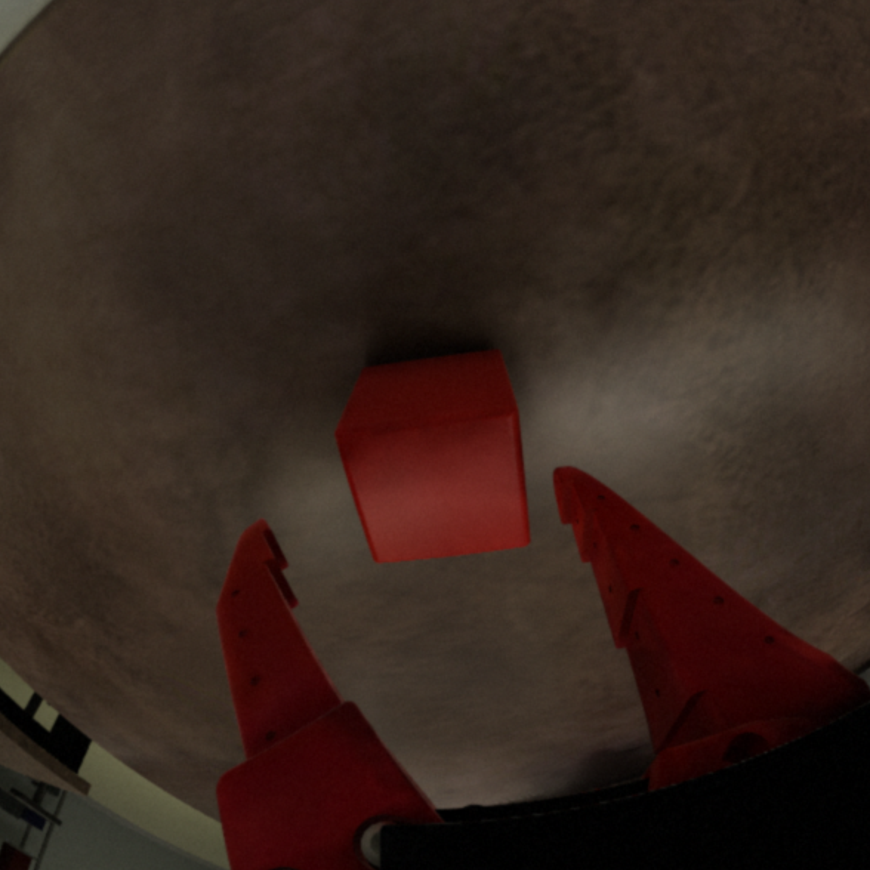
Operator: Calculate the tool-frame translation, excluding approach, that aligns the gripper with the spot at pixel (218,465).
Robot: 8.0 cm to the left; 2.0 cm down
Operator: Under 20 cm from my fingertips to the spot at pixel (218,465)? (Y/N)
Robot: Y
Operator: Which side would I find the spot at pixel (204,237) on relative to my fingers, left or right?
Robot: Left
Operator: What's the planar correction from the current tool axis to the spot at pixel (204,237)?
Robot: 6.9 cm to the left; 5.0 cm up
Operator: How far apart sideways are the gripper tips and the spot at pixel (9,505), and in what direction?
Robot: 21.1 cm to the left
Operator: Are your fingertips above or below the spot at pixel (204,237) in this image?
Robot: Below
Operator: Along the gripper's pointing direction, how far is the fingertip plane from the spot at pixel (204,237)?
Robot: ~4.3 cm
